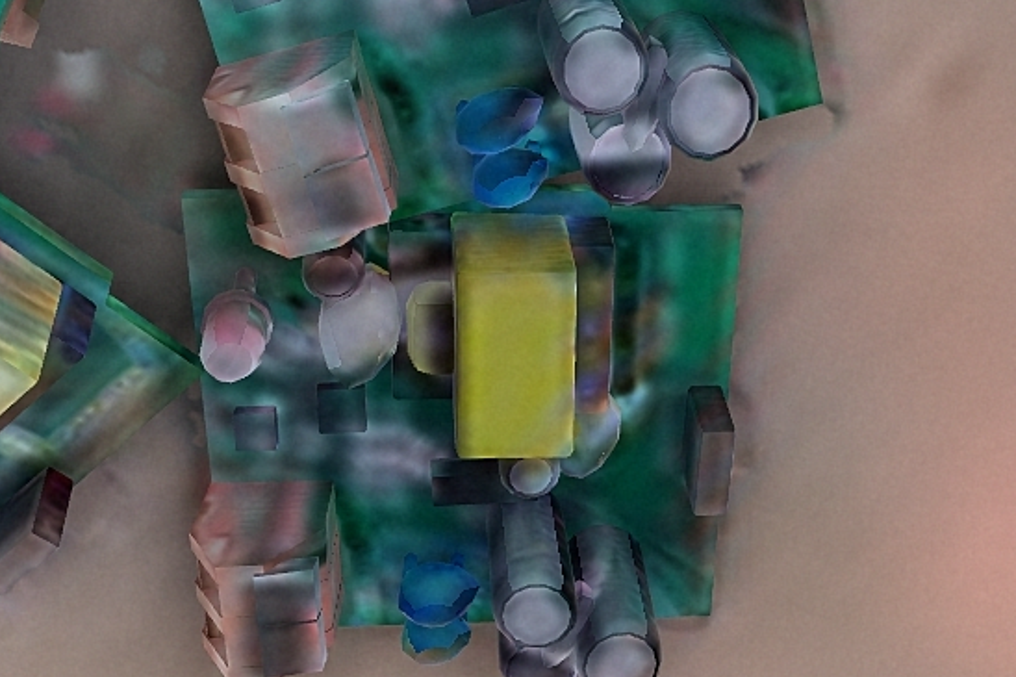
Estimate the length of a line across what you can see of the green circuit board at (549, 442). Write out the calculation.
True size ≈ 4.8 cm
Opposite edges: (208, 442), (735, 442)
Size in the image = 735 - 208 = 527 px
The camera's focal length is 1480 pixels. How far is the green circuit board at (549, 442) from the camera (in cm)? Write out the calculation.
Distance from the camera = focal length * true size / size in the image = 1480 * 4.8 / 527 = 13.5 cm
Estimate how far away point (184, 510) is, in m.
0.143
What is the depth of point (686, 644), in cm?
15.1
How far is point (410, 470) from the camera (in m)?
0.138
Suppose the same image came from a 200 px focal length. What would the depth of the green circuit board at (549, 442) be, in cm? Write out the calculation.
Distance from the camera = focal length * true size / size in the image = 200 * 4.8 / 527 = 1.8 cm
